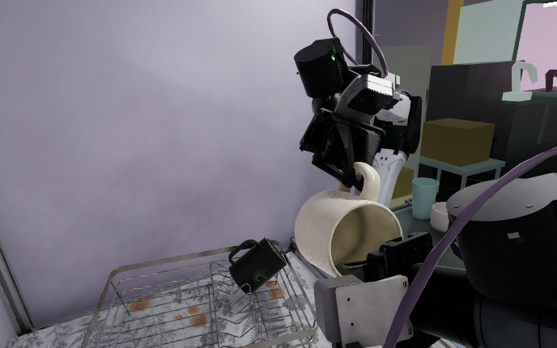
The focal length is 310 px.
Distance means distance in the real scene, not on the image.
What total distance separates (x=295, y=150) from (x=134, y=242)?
0.518 metres

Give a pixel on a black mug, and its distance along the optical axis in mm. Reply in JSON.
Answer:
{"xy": [245, 269], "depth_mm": 689}

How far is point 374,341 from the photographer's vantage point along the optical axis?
24.4 cm

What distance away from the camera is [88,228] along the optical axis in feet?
2.464

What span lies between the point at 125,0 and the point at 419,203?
1020mm

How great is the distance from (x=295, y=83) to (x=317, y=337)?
64.7 centimetres

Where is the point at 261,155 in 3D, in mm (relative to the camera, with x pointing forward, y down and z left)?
(900, -52, 51)

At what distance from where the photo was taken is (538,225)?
170 mm

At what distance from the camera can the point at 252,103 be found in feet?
2.787

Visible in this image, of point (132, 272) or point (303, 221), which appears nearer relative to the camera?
point (303, 221)

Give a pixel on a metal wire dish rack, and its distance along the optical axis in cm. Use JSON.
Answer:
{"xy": [263, 343], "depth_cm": 50.2}

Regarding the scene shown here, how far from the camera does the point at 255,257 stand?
27.37 inches

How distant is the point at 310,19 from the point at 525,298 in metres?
0.841

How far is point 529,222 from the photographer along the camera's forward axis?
0.557 ft

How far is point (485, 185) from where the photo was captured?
0.215m

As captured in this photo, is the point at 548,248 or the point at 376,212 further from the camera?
the point at 376,212

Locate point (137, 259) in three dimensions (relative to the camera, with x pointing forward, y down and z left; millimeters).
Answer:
(821, 229, 379)

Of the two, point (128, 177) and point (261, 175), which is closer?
point (128, 177)

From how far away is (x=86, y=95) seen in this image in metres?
0.682
